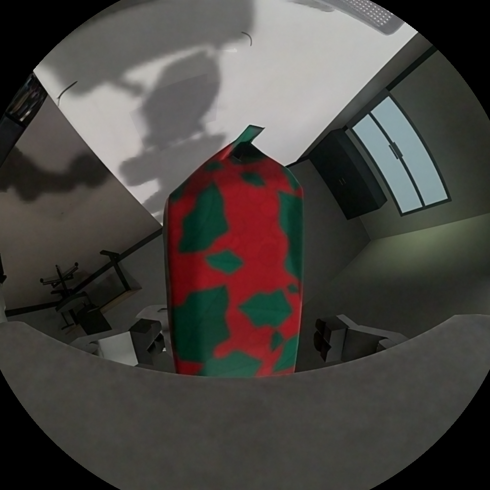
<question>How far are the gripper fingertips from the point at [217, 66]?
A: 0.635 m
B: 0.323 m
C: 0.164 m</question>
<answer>B</answer>
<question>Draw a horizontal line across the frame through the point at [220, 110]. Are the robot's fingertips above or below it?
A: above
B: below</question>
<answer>B</answer>
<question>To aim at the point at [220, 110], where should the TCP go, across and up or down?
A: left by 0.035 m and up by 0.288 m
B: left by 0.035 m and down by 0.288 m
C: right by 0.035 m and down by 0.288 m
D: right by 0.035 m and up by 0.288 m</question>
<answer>A</answer>
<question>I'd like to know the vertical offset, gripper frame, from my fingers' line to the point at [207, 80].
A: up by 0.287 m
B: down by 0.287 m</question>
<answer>A</answer>
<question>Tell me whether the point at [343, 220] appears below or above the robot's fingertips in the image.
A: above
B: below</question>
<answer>A</answer>
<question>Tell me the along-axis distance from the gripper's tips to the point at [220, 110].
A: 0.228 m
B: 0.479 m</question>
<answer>A</answer>
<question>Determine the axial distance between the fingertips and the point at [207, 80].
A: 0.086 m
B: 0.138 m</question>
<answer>B</answer>
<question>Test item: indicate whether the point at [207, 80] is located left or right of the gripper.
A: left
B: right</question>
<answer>A</answer>
